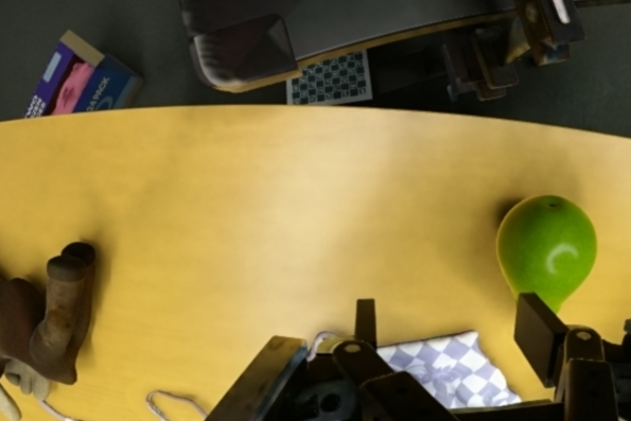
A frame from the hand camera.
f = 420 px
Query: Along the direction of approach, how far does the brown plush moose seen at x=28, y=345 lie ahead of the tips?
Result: 71 mm
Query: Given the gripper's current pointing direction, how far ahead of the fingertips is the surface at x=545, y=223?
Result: 71 mm
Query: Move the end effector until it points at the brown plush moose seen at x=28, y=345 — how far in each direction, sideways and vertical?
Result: Left by 305 mm; down by 75 mm
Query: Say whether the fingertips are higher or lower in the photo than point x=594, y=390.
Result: Higher
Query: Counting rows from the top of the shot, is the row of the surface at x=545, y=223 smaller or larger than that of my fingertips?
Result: Smaller
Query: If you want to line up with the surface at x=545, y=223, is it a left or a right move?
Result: Right
